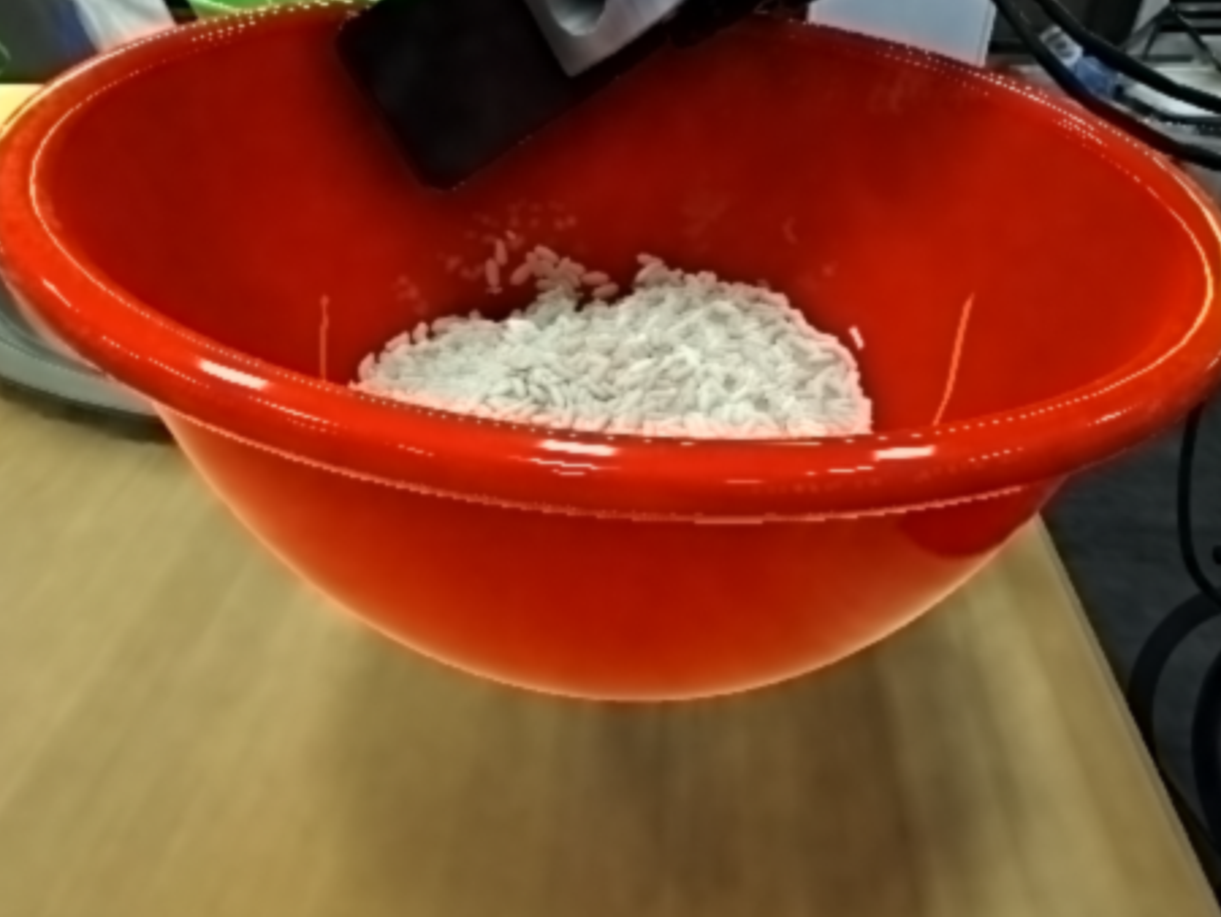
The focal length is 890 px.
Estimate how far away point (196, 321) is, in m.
0.094
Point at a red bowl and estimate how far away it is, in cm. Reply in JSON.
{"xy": [975, 340], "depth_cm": 11.2}
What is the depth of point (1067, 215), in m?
0.100
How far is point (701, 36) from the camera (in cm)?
11.8
